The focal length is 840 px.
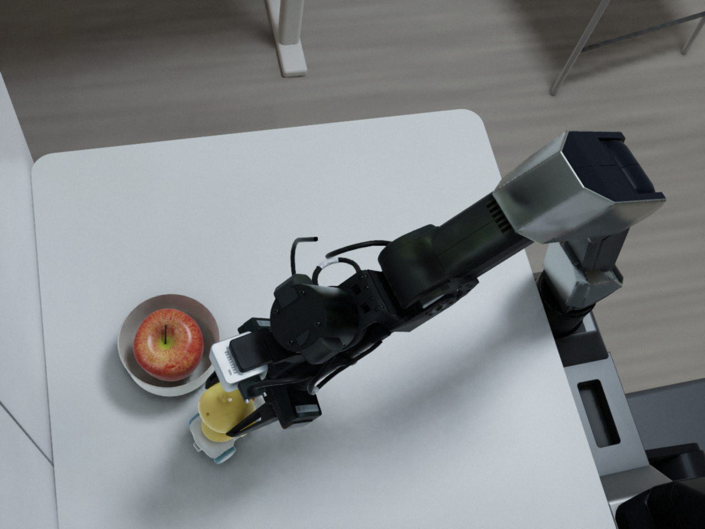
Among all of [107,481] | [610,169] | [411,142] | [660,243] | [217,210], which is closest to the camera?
[610,169]

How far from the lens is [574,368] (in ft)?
3.872

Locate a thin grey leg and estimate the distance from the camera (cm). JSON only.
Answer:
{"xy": [586, 35], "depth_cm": 196.3}

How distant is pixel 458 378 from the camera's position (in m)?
1.008

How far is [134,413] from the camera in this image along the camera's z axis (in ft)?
3.083

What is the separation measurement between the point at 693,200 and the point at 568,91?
1.357 ft

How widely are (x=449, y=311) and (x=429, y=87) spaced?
1.179 metres

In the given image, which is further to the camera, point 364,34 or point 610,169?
point 364,34

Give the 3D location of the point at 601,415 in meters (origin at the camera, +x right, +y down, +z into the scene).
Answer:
(0.350, 0.212, 1.184)

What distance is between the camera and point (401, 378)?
999mm

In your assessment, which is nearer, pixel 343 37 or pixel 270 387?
pixel 270 387

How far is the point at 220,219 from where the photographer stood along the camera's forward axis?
1.054 metres

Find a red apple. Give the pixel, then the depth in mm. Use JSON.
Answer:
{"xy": [166, 342], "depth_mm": 912}

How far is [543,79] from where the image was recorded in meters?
2.169

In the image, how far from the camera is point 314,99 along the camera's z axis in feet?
6.719

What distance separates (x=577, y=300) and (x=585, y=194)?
350 mm

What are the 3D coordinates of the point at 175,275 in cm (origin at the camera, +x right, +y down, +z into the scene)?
(-21.3, 1.3, 101.5)

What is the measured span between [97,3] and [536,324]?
1521mm

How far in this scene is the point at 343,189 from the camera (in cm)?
109.6
